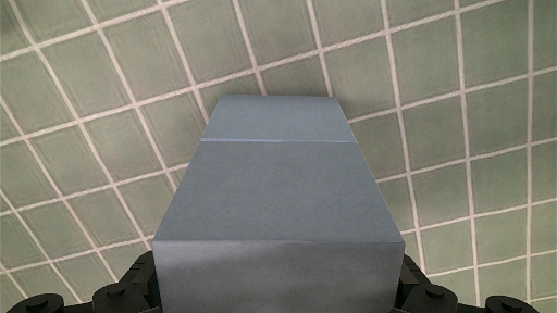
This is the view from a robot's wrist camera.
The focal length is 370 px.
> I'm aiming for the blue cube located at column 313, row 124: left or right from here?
Going by the photo, right.
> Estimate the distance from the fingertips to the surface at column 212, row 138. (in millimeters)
Approximately 59 millimeters.
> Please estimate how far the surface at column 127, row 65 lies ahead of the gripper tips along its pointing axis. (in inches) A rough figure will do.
3 inches in the pointing direction.
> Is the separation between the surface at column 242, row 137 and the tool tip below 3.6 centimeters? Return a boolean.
false
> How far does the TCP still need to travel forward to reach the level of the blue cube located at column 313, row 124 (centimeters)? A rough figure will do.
About 4 centimeters.
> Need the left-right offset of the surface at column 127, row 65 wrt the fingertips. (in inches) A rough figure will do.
Close to 3 inches to the left.
